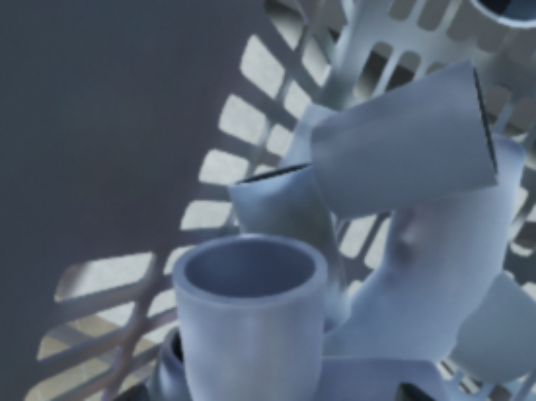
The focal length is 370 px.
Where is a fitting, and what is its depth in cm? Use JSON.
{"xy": [390, 148], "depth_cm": 11.8}
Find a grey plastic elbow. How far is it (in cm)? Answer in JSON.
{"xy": [279, 364], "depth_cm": 10.4}
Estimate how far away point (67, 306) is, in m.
0.100
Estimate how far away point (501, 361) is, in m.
0.152
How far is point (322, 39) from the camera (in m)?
0.162
